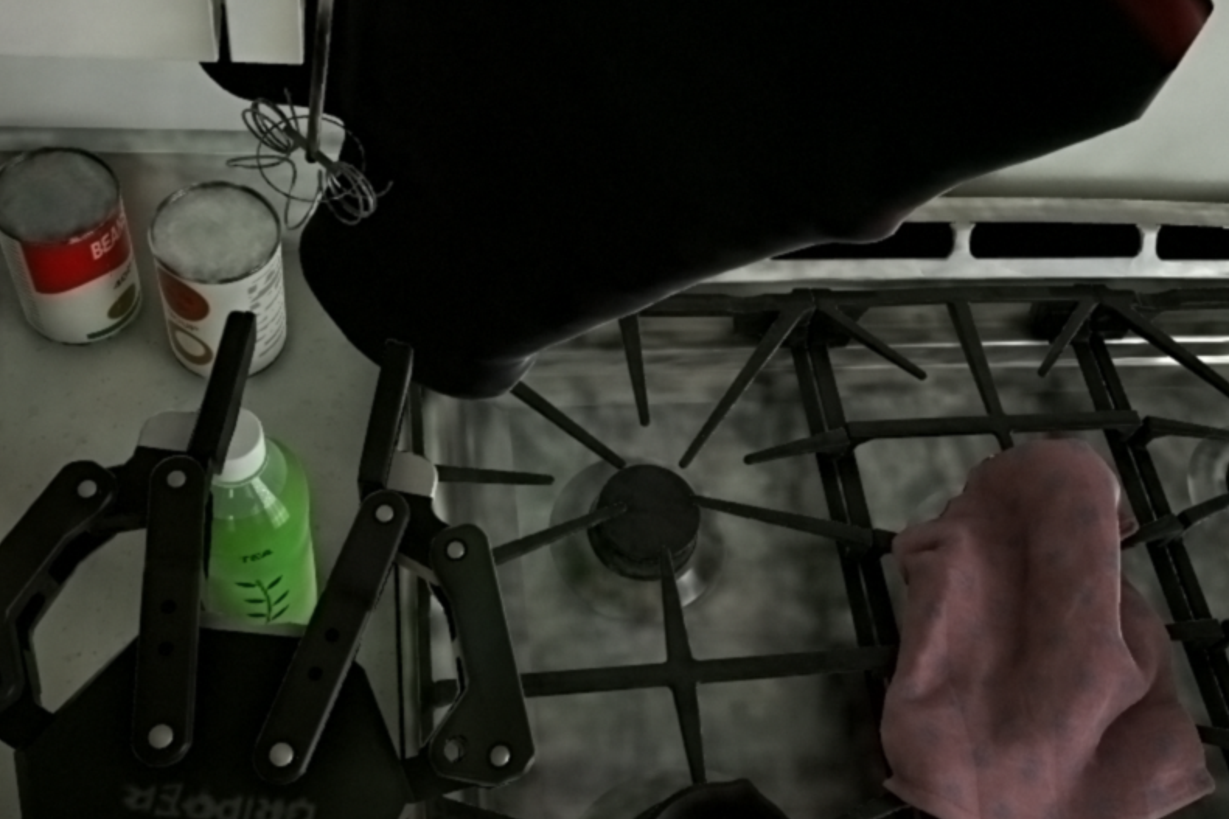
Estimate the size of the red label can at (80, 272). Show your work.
Real span ≈ 12.9 cm
Opposite edges: (35, 147), (105, 341)
Span in pixels = √((105 − 35)² + (341 − 147)²) = 206 px
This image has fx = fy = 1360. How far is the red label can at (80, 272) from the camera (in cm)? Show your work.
Depth = focal length × real span / span in pixels = 1360 × 12.9 / 206 = 85.2 cm
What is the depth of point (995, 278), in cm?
101.7
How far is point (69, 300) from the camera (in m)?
0.815
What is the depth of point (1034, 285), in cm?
102.1
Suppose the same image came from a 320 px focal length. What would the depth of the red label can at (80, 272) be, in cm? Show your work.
Depth = focal length × real span / span in pixels = 320 × 12.9 / 206 = 20.0 cm
